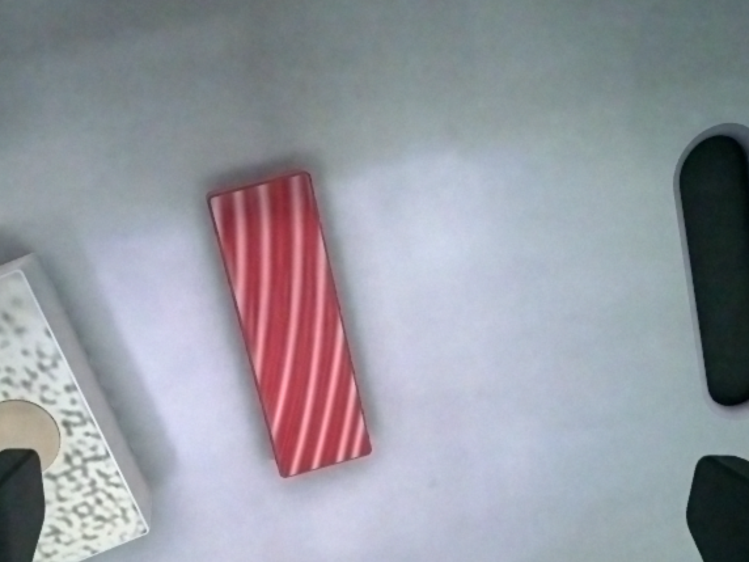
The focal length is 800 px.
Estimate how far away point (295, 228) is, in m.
0.191
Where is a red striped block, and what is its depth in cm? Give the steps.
Pixel: (271, 210)
Edge pixels: (256, 179), (331, 464)
Size in pixels = sqrt((331 - 256)^2 + (464 - 179)^2) = 295 px
Physical size ≈ 7.5 cm
Depth = focal length * physical size / size in pixels = 800 * 7.5 / 295 = 20.3 cm
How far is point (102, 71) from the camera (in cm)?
18.6
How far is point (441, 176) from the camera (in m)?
0.203
